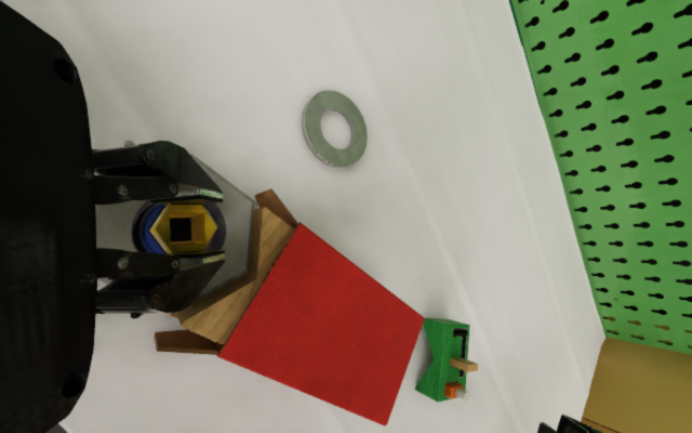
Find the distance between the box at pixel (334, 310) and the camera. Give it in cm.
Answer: 21.8 cm
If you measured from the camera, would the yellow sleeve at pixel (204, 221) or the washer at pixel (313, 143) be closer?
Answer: the yellow sleeve
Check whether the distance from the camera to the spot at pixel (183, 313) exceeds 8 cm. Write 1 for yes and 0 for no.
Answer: 1
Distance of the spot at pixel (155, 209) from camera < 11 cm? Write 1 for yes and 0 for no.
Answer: 0
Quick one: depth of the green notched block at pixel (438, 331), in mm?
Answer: 352 mm
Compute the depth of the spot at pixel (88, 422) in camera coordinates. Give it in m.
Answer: 0.183 m
